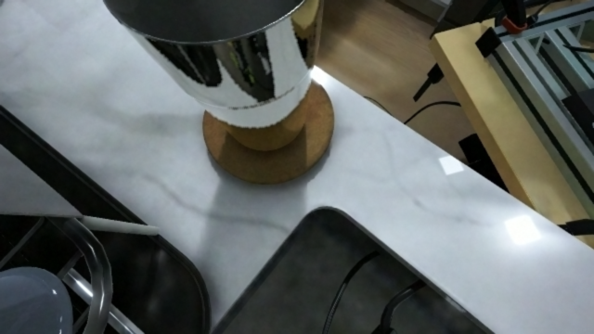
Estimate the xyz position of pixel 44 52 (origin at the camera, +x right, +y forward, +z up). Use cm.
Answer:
(-23.6, 19.4, 10.7)

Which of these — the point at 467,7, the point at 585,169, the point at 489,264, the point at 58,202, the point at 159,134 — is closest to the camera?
the point at 58,202

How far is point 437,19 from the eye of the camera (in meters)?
1.376

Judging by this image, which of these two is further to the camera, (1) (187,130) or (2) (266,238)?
(1) (187,130)

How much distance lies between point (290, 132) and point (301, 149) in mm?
24

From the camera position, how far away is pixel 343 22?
1.405m

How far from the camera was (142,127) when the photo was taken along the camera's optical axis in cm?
16.9

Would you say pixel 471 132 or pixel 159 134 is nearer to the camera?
pixel 159 134

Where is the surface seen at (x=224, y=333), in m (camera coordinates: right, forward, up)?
(-0.117, 0.334, -0.267)

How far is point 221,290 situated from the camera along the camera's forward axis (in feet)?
0.441

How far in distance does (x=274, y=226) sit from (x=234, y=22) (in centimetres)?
12.5

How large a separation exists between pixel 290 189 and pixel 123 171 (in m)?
0.128

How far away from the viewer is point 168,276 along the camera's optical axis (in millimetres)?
131

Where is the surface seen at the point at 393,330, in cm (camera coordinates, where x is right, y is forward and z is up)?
(6.6, 14.3, -11.2)

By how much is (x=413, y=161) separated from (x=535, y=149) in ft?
1.179

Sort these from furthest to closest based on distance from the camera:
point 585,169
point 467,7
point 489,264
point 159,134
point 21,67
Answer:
point 467,7 → point 585,169 → point 21,67 → point 159,134 → point 489,264

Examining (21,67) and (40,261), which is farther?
(21,67)

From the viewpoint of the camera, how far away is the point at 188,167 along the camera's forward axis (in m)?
0.159

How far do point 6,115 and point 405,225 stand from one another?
310 millimetres

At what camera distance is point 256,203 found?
149 millimetres

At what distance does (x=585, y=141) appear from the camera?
313 mm

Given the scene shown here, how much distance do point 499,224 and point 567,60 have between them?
428mm

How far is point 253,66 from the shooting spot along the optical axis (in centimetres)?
6.2
